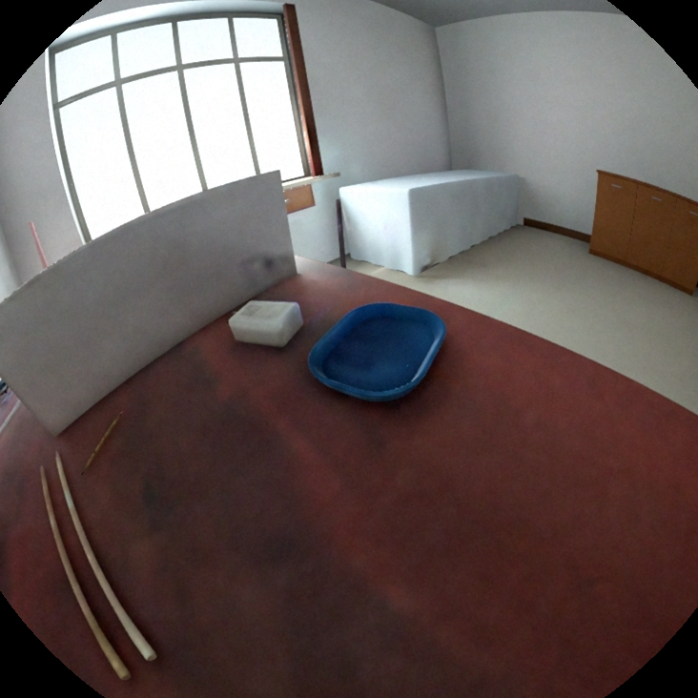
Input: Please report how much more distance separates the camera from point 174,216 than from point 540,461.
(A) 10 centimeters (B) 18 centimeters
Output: A
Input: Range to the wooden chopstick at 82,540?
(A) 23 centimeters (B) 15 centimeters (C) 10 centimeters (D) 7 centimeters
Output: C
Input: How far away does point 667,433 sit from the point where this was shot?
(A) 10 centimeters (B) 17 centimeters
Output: A
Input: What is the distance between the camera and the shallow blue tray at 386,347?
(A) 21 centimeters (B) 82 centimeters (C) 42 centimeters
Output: A
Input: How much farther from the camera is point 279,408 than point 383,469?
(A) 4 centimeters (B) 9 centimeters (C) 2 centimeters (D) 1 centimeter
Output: A
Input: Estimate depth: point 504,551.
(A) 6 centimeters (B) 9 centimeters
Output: B
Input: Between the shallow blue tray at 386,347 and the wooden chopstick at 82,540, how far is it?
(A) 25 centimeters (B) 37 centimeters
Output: A
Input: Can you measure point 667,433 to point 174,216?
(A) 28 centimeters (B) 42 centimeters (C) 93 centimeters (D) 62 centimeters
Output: B
